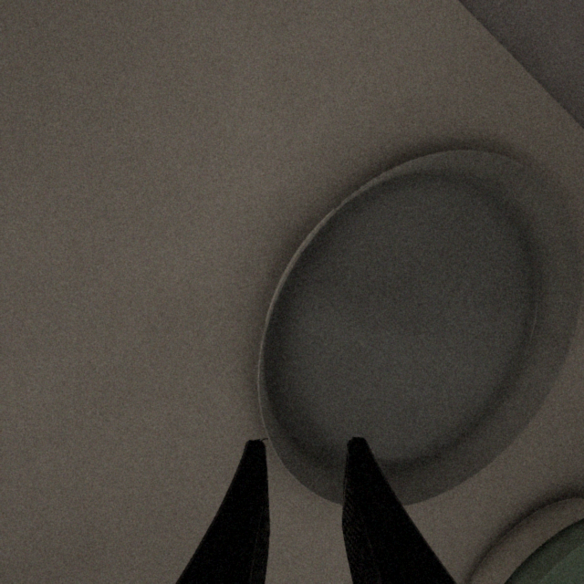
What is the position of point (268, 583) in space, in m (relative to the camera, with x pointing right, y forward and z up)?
(-0.014, 0.198, -0.174)

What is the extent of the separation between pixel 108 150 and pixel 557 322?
0.242m

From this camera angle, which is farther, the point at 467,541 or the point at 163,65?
the point at 467,541

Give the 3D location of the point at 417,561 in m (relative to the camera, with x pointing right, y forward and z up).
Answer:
(0.024, 0.063, -0.051)

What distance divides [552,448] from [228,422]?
0.256 meters

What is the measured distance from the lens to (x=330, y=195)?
5.72 inches

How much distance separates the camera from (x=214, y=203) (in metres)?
0.131

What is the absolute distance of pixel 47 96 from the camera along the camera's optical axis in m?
0.107

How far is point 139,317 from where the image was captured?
0.134 metres

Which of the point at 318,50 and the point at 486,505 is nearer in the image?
the point at 318,50

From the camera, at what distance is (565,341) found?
0.633 ft

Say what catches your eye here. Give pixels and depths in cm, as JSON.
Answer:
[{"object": "grey round dish", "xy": [472, 345], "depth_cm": 19.4}]

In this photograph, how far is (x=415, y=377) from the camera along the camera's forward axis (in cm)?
18.7

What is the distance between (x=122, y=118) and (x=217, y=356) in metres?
0.098

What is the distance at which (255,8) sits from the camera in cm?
11.8

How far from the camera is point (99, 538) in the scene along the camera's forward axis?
155mm

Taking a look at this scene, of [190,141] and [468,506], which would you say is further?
[468,506]

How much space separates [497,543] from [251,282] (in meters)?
0.298
